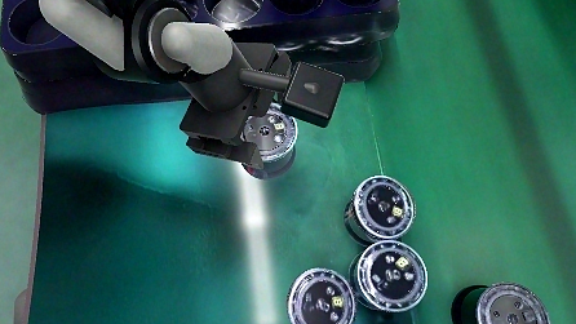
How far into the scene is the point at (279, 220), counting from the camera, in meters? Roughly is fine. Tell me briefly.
0.50 meters.
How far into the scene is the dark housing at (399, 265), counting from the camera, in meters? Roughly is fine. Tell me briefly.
Somewhere near 0.42 meters.
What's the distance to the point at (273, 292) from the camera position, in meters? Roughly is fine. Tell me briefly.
Roughly 0.47 meters from the viewpoint.
